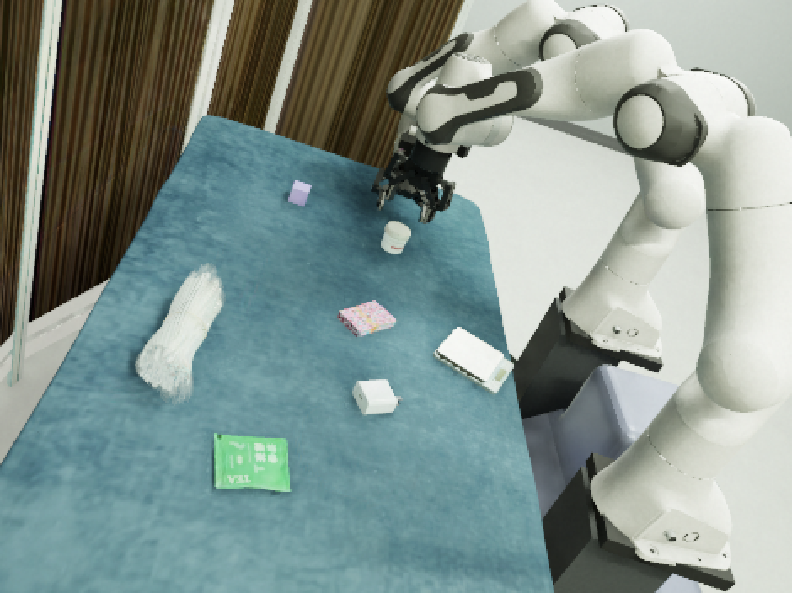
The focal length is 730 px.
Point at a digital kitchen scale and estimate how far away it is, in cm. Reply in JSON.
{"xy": [467, 354], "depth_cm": 130.4}
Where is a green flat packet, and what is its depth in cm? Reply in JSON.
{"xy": [243, 465], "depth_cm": 96.5}
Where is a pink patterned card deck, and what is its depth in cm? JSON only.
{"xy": [358, 319], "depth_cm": 128.5}
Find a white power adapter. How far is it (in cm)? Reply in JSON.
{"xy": [374, 403], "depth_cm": 111.2}
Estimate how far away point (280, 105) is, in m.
2.33
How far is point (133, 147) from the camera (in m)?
1.79
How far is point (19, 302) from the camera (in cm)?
169.4
